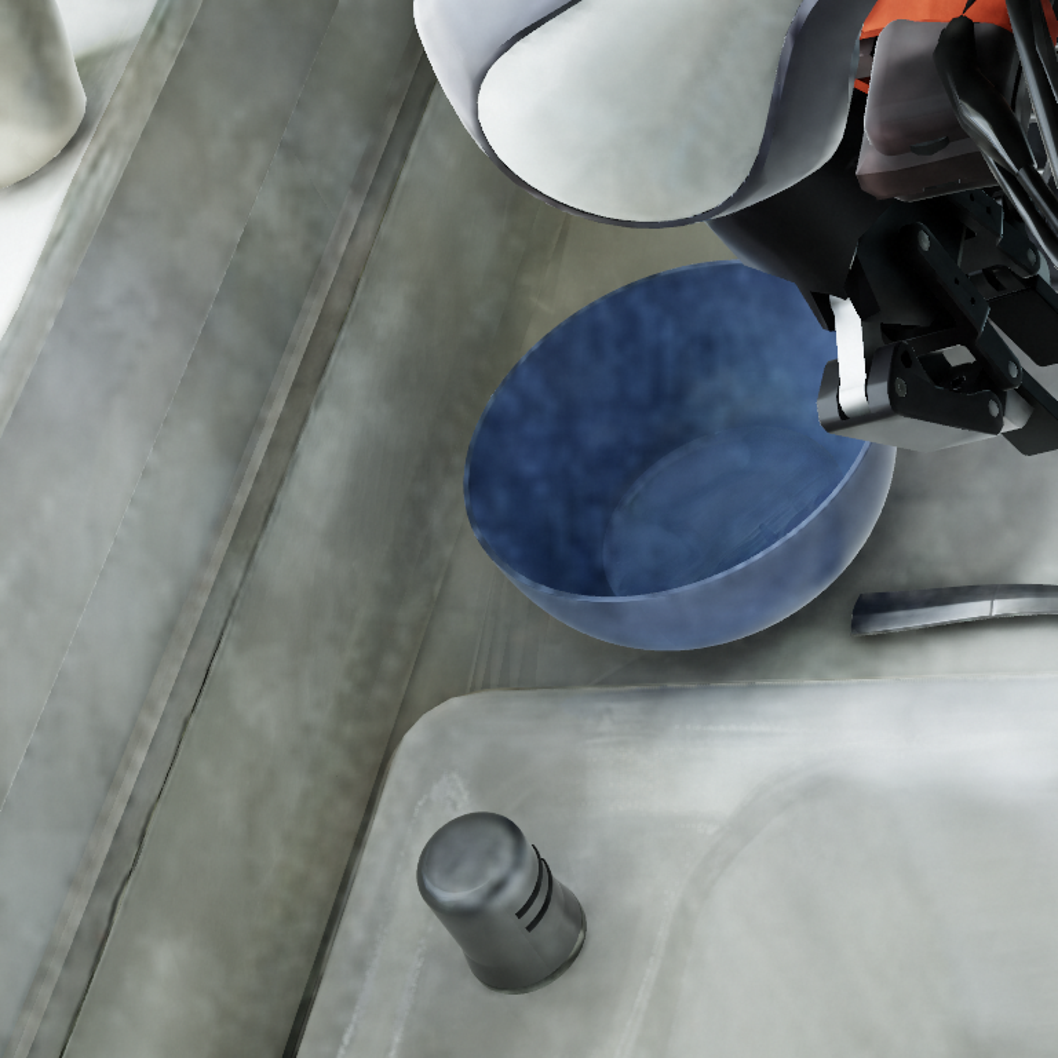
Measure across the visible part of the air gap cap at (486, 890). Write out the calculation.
Physical size ≈ 6.8 cm
Endpoints: (437, 830), (559, 977)
Size in the image = √((559 − 437)² + (977 − 830)²) = 191 px
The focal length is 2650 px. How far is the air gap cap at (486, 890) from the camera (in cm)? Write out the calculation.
Depth = focal length × physical size / size in the image = 2650 × 6.8 / 191 = 94.3 cm
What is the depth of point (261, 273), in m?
1.048
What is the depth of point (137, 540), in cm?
96.4
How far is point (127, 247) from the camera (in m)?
0.939
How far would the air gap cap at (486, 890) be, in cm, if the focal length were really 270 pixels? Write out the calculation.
Depth = focal length × physical size / size in the image = 270 × 6.8 / 191 = 9.6 cm
